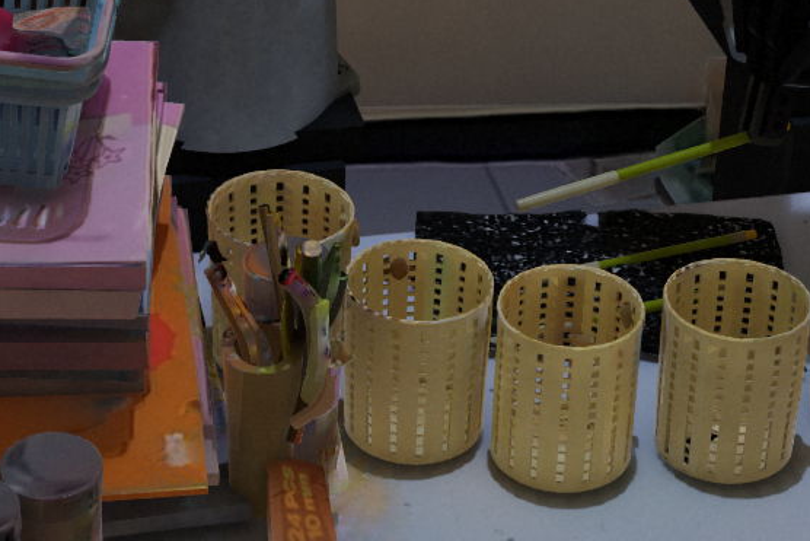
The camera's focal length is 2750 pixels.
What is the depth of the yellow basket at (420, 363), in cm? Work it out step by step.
Physical size ≈ 12.8 cm
Opposite edges: (402, 463), (422, 239)
Size in the image = √((422 - 402)² + (463 - 239)²) = 225 px
Depth = focal length × physical size / size in the image = 2750 × 12.8 / 225 = 156.4 cm
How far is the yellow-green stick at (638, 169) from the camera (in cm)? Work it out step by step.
Physical size ≈ 14.9 cm
Opposite edges: (515, 206), (748, 137)
Size in the image = √((748 - 515)² + (206 - 137)²) = 243 px
Depth = focal length × physical size / size in the image = 2750 × 14.9 / 243 = 168.6 cm
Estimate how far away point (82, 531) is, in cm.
134.7
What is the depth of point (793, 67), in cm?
158.2
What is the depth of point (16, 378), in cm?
147.9
